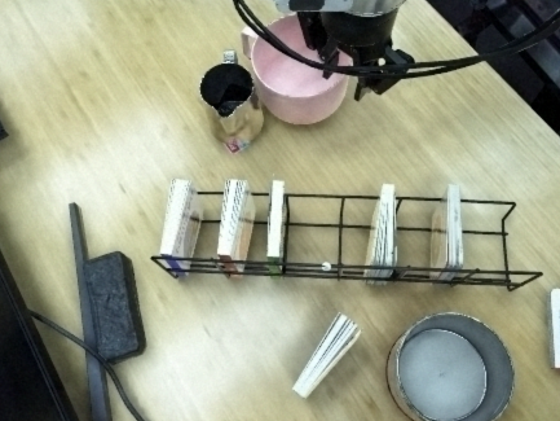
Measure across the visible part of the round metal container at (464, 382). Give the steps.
True size ≈ 12.9 cm
Opposite edges: (385, 373), (514, 373)
Size in the image = 514 − 385 = 129 px
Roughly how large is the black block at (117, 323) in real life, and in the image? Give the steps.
True size ≈ 12.9 cm
Opposite edges: (105, 254), (124, 361)
Size in the image = √((124 − 105)² + (361 − 254)²) = 109 px
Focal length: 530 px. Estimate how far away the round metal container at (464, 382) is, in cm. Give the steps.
Distance = focal length × true size ÷ size in the image = 530 × 12.9 ÷ 129 = 53.0 cm
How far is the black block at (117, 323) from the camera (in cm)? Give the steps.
Distance = focal length × true size ÷ size in the image = 530 × 12.9 ÷ 109 = 62.7 cm
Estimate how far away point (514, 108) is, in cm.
70.7
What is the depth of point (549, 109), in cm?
108.9
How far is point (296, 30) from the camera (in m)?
0.701
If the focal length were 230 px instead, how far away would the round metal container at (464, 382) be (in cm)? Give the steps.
Distance = focal length × true size ÷ size in the image = 230 × 12.9 ÷ 129 = 23.0 cm
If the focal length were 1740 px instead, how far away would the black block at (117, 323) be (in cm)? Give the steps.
Distance = focal length × true size ÷ size in the image = 1740 × 12.9 ÷ 109 = 205.9 cm
